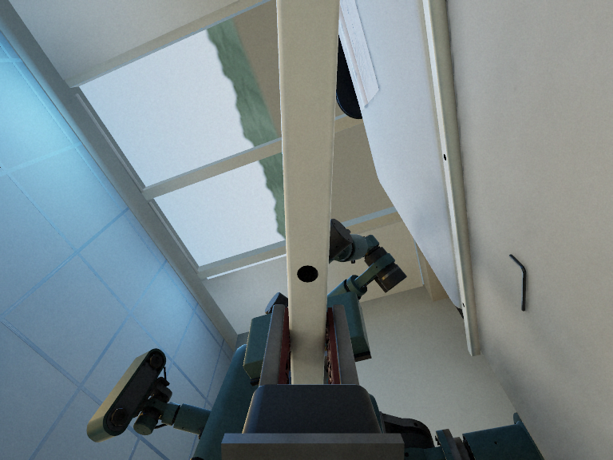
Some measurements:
Query: If I'm looking through this camera, how far away is point (377, 59)?
Result: The camera is 23.9 in from point (377, 59).
Query: Compared with the white instruction booklet located at (353, 36), is point (337, 227) farther from the camera?
Result: no
Query: Tell me if point (564, 134) is farther away than the white bar located at (309, 41).
Result: yes
Query: Of point (591, 369) and point (475, 309), which one is farther from the camera?
Result: It would be point (475, 309).
